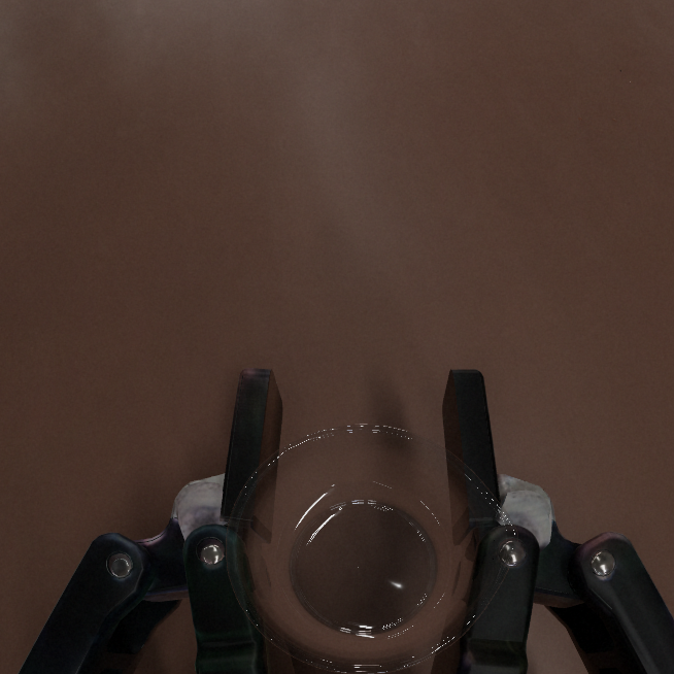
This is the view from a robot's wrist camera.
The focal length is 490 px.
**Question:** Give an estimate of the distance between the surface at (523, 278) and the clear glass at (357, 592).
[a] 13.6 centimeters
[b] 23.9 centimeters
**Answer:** a

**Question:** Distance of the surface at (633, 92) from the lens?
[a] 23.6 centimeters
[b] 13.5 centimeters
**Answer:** a

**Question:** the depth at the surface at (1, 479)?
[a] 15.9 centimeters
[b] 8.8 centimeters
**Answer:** a

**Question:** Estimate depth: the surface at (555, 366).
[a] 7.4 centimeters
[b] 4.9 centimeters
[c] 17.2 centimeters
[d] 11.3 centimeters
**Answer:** c

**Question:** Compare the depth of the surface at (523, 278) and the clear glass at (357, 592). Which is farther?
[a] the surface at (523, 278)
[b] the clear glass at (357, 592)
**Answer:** a

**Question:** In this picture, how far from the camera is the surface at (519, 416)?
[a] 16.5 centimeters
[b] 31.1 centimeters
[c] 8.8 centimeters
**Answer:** a

